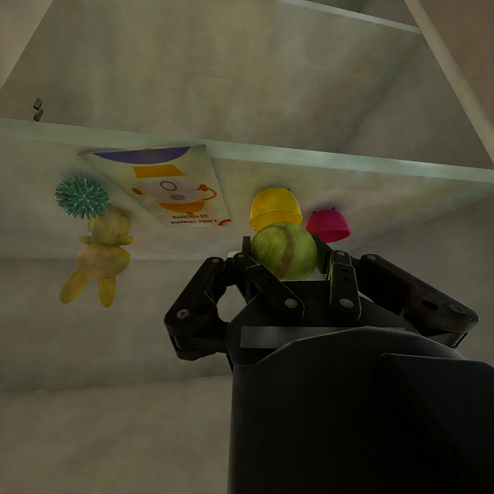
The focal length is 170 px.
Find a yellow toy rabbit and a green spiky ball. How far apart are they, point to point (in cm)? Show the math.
Yellow toy rabbit: at (108, 258), depth ≈ 20.0 cm
Green spiky ball: at (84, 193), depth ≈ 15.9 cm
Offset in the image plane ≈ 6.6 cm
Depth offset = 20.0 − 15.9 = 4.1 cm
Straight-line distance = √(offset in the image plane² + depth offset²) = √(6.6² + 4.1²) = 7.8 cm
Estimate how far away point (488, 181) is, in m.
0.18
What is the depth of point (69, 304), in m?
0.44
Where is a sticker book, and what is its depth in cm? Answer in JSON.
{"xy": [169, 197], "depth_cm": 19.5}
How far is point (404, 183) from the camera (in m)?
0.18
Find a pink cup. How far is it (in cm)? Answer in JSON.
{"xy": [320, 221], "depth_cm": 21.7}
